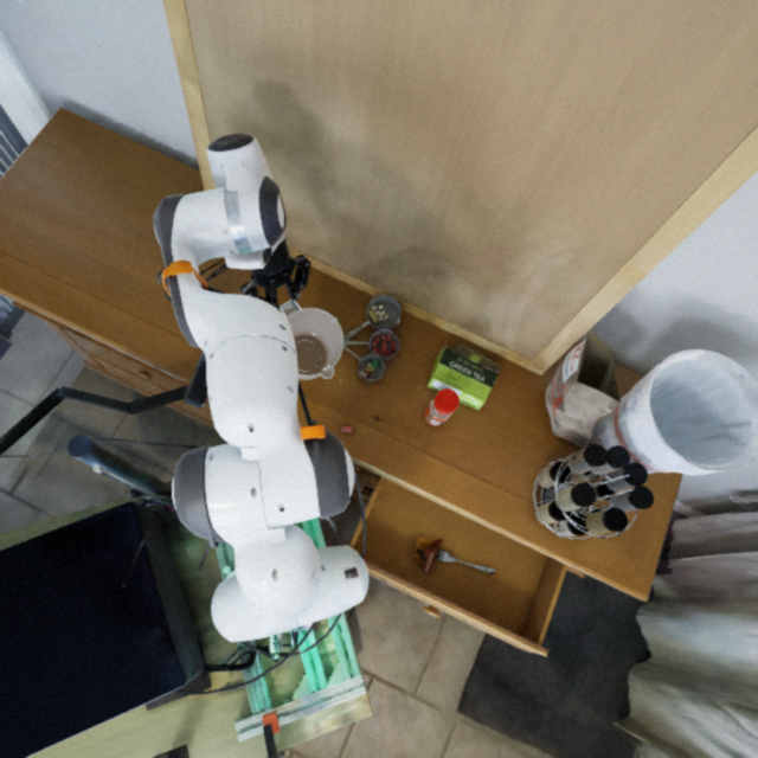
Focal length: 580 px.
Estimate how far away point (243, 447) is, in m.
0.668
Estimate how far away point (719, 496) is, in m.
2.000
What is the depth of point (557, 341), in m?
1.278
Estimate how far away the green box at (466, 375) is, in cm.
136.9
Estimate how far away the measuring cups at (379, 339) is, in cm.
142.4
